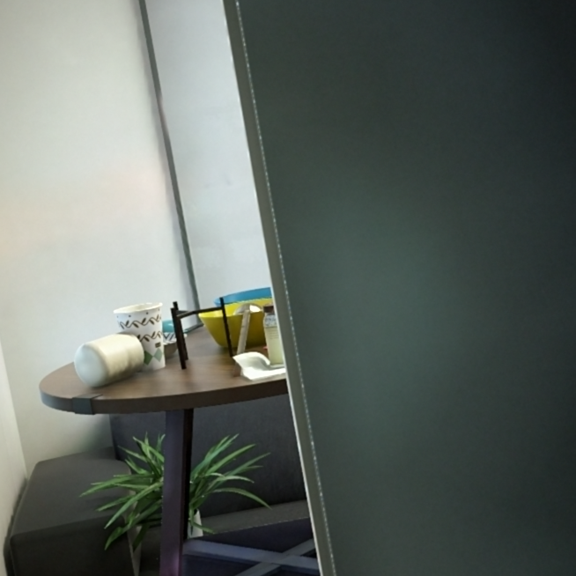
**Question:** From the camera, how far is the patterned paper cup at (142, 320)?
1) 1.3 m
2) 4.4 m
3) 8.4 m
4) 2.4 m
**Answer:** 4)

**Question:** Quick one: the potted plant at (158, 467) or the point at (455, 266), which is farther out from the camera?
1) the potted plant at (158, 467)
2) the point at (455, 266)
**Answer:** 1)

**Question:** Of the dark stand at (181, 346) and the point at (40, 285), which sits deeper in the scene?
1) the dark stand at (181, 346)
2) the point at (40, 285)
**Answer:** 2)

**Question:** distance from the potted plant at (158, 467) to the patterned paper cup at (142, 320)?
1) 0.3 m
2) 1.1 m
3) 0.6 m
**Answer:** 2)

